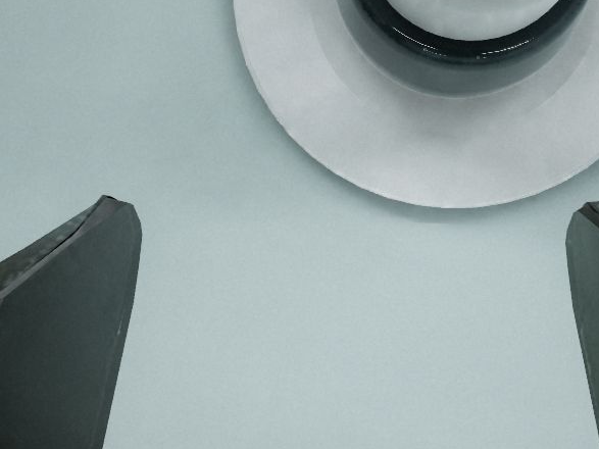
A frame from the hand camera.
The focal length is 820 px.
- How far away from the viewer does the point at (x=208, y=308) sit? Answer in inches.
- Around 10.1 inches.
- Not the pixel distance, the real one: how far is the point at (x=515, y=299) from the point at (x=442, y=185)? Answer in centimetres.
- Around 4.2 centimetres.
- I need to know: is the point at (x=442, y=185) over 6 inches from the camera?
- Yes.
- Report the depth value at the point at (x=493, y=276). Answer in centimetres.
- Around 25.0 centimetres.
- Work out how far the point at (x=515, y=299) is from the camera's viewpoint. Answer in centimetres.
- Around 24.9 centimetres.
